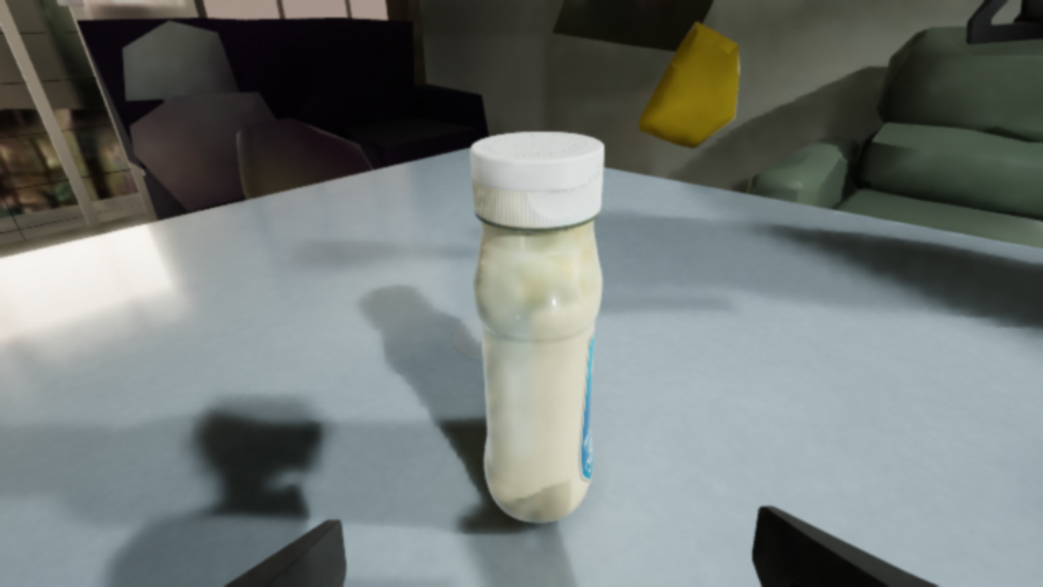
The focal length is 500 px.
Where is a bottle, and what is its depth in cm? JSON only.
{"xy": [531, 355], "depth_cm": 15.7}
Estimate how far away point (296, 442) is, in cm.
23.3
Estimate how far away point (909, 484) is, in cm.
20.6
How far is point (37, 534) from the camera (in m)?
0.192
